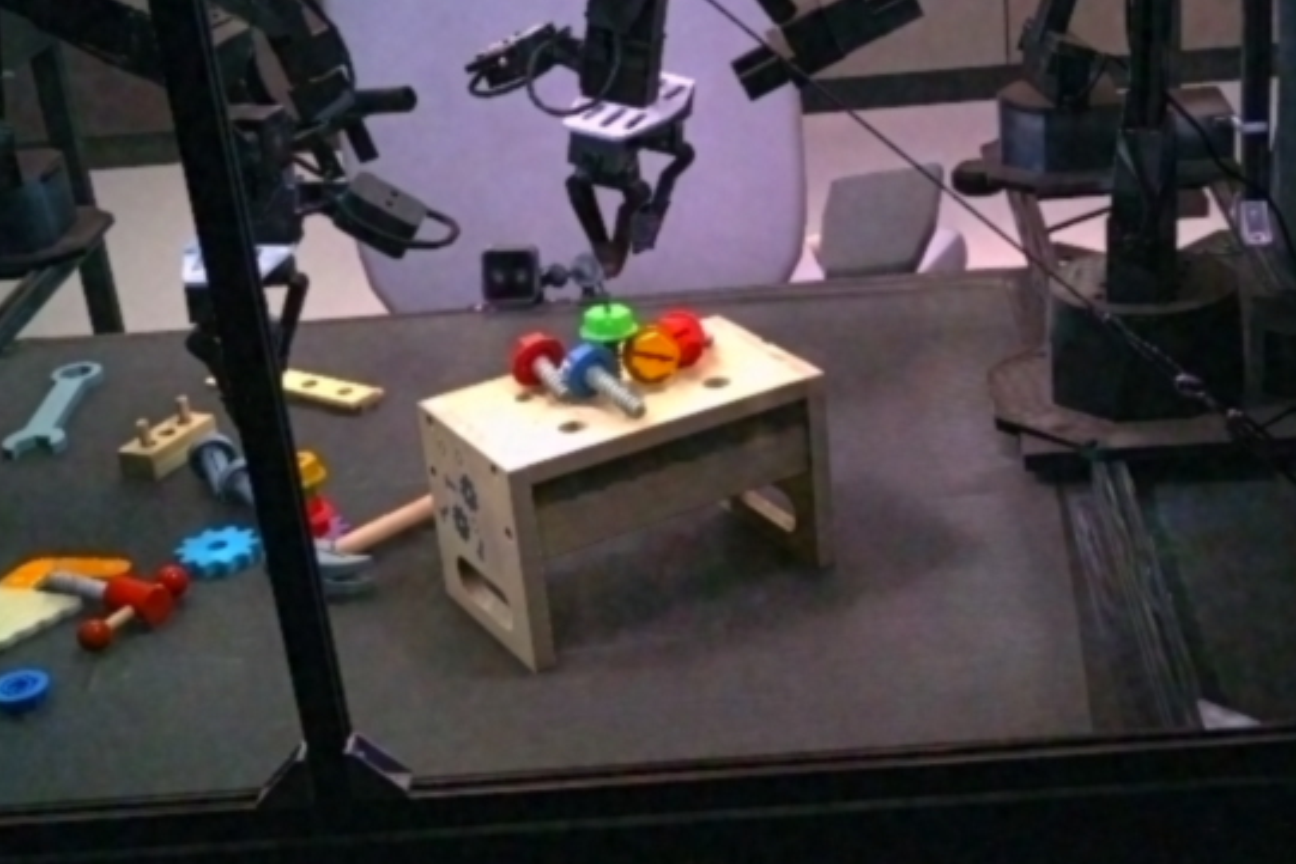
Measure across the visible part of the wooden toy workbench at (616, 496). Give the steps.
Actual size ~ 24.1 cm
Opposite edges: (440, 547), (828, 436)
Apparent size = sqrt((828 - 440)**2 + (547 - 436)**2) = 404 px
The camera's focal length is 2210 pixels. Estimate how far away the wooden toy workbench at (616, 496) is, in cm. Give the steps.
Depth = focal length * actual size / apparent size = 2210 * 24.1 / 404 = 131.8 cm
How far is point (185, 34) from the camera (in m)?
0.943
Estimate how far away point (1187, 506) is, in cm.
137.7
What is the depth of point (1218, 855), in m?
1.147
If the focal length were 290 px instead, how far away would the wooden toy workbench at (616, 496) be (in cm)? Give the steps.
Depth = focal length * actual size / apparent size = 290 * 24.1 / 404 = 17.3 cm
